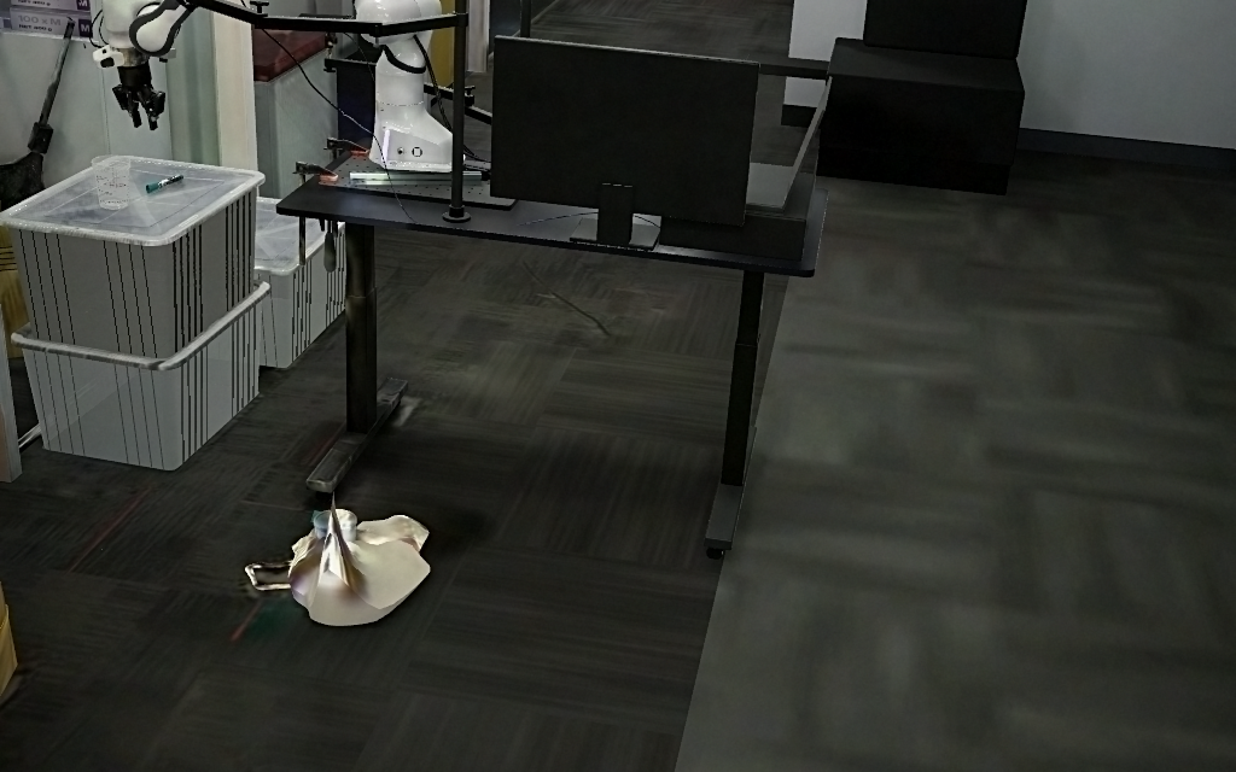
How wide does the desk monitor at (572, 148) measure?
1.8 feet
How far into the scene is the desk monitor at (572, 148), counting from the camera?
10.5 feet
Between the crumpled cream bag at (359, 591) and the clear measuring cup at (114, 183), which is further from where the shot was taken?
the clear measuring cup
